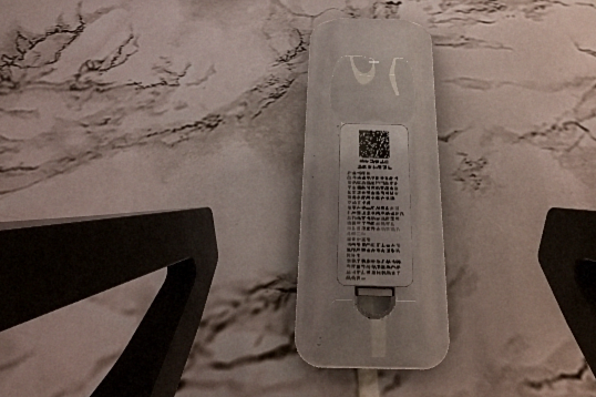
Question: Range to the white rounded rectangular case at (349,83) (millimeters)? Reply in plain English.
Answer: Maybe 145 mm.

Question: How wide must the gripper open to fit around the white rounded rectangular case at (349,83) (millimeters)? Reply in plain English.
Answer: Best guess: 50 mm.

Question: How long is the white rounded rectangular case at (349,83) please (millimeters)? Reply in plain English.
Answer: About 128 mm.

